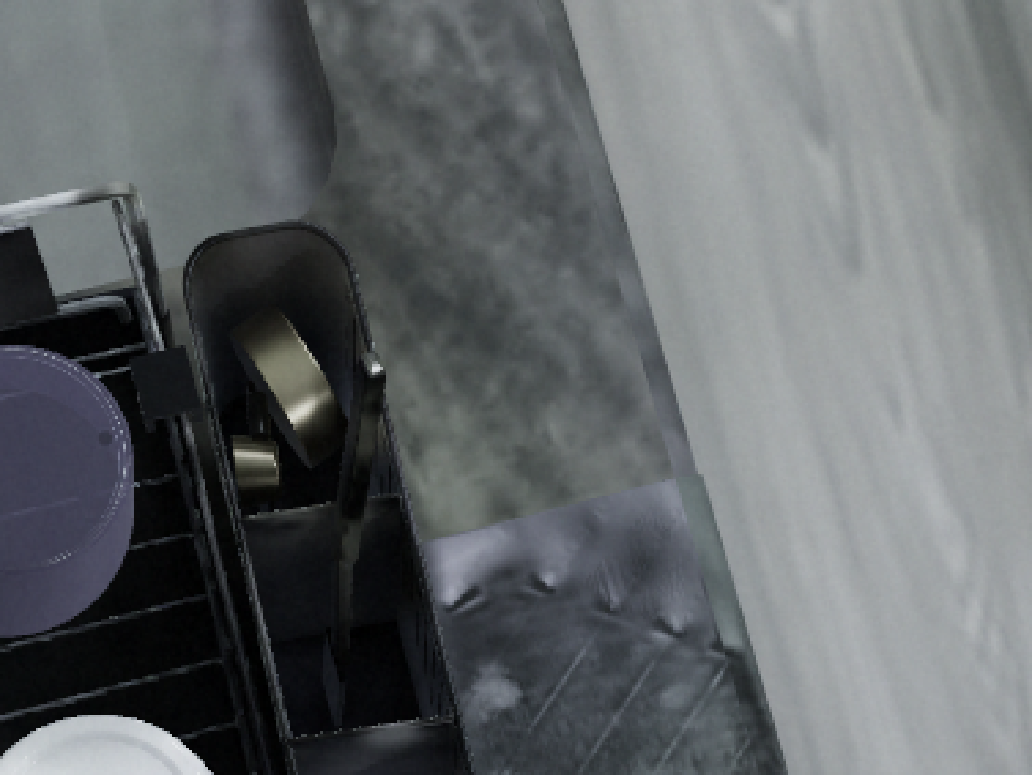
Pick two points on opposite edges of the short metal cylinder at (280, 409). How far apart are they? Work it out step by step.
Actual span ≈ 3.1 cm
Edge pixels: (247, 409), (341, 409)
Span in the image = 341 − 247 = 94 px
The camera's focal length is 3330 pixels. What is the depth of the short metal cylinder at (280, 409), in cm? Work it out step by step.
Depth = focal length × actual span / span in the image = 3330 × 3.1 / 94 = 109.8 cm
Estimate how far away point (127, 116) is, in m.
1.351
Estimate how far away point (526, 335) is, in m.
1.194
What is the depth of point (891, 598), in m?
2.081
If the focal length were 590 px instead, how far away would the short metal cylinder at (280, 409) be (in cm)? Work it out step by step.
Depth = focal length × actual span / span in the image = 590 × 3.1 / 94 = 19.5 cm
